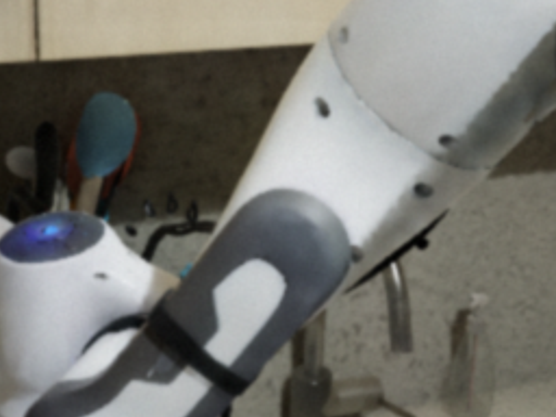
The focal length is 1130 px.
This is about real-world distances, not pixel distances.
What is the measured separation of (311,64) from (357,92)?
0.039 m

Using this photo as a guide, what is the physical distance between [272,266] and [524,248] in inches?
43.72

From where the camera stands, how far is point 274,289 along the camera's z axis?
55.0 centimetres

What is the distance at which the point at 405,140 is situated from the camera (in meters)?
0.533

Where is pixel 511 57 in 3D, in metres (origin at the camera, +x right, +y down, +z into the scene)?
(0.102, -0.066, 0.506)

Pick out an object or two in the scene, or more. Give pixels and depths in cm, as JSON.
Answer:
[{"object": "transparent soap dispenser", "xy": [472, 374], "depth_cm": 153.4}]

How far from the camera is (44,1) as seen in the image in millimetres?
906

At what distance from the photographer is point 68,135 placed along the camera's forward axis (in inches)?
49.70

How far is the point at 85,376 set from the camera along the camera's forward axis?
24.74 inches

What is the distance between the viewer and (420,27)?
51.2 cm

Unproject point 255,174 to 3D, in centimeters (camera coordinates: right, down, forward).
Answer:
(-1.2, -1.7, 56.2)

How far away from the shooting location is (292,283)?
546mm

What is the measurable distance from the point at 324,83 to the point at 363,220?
0.069 m

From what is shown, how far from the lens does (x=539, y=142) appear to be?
155.5 centimetres
